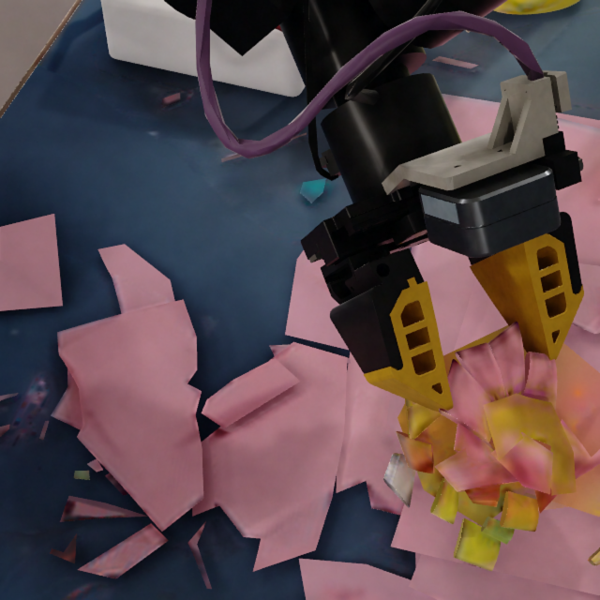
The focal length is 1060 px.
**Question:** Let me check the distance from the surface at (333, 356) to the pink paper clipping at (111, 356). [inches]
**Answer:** 4.7

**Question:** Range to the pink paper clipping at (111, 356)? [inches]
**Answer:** 22.2

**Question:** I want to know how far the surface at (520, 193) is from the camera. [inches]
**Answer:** 15.6

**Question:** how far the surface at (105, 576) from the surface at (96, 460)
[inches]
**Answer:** 2.4

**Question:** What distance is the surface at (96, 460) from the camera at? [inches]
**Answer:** 21.0

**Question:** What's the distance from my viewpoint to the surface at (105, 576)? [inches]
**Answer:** 19.7

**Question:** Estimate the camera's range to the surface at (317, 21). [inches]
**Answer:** 18.6

